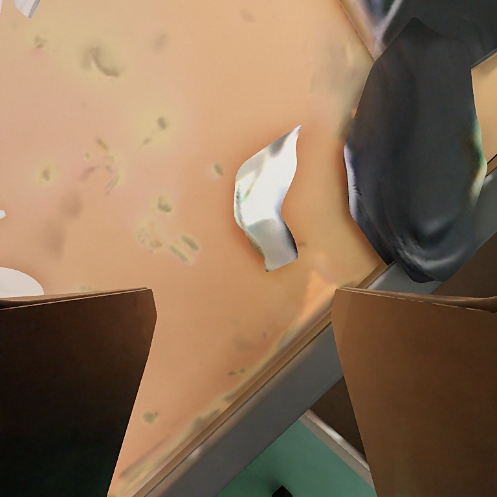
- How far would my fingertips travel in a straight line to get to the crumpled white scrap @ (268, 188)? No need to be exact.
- 9 centimeters
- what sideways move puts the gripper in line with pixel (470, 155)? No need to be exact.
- 10 centimeters to the right
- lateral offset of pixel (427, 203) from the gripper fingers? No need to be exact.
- 8 centimeters to the right
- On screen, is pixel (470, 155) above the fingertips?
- yes
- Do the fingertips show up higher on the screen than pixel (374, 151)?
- no
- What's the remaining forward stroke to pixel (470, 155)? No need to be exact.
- 9 centimeters
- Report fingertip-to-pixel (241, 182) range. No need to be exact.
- 9 centimeters
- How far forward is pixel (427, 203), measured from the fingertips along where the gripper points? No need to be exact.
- 7 centimeters
